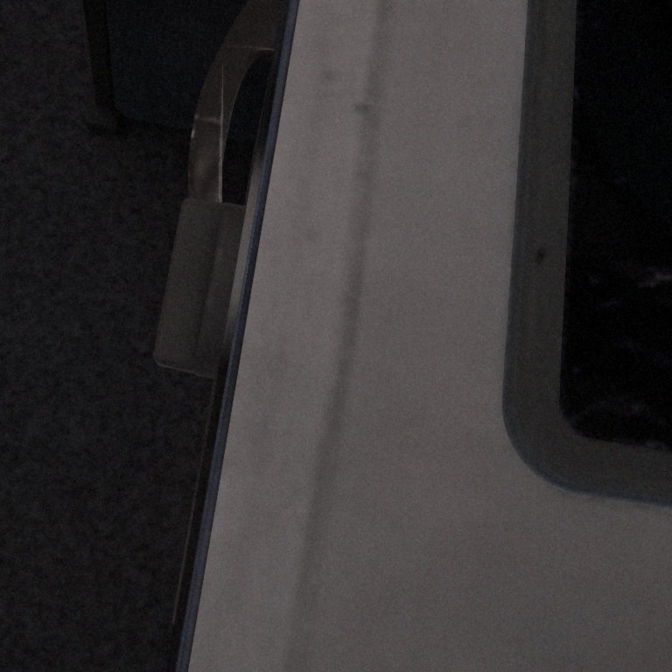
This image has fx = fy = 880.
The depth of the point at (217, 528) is 12.9 cm.
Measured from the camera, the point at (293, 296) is 14.2 cm away.
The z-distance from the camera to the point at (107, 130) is 82.9 cm.
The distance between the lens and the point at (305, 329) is 14.1 cm.
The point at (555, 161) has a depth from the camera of 15.4 cm.
